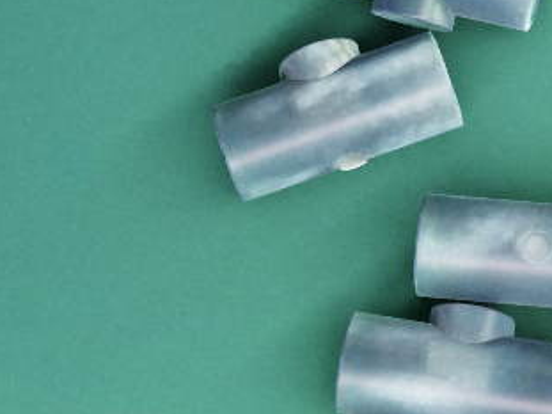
How long is the grey cylinder at [398, 86] in actual size, in centimeters?
10.9
For my lab report, what is the width of the grey cylinder at [398, 86], in centimeters?
6.2
The grey cylinder at [398, 86] is how far from the camera, in centimeters?
115.6
